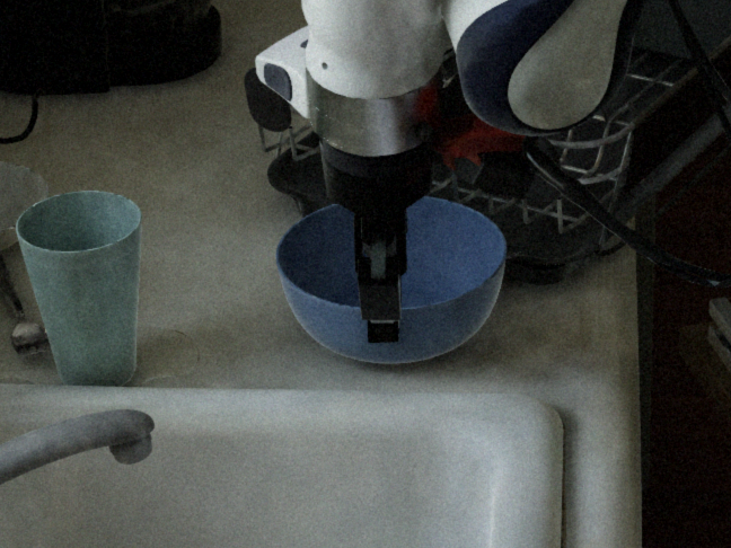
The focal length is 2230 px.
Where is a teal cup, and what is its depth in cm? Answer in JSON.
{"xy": [84, 255], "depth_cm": 153.6}
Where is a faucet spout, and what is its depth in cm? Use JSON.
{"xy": [11, 465], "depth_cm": 128.8}
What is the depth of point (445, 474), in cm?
155.2
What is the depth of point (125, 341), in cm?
159.9
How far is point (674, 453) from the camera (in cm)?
306.9
